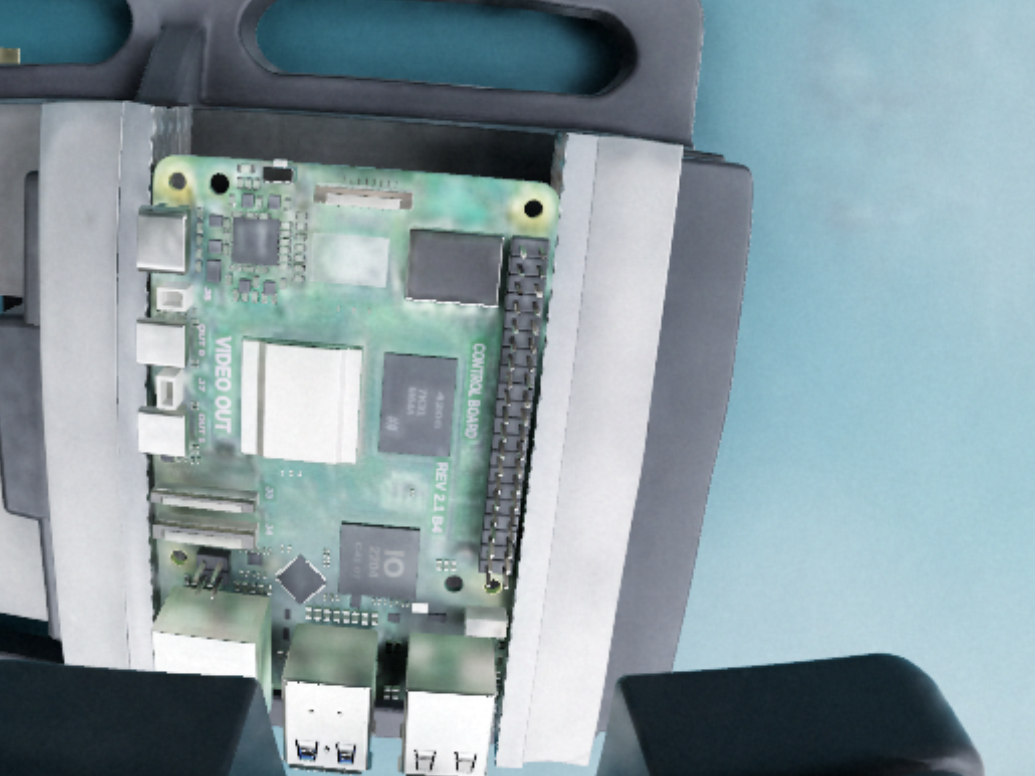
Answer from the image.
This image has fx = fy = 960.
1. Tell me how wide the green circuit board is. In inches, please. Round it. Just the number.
2
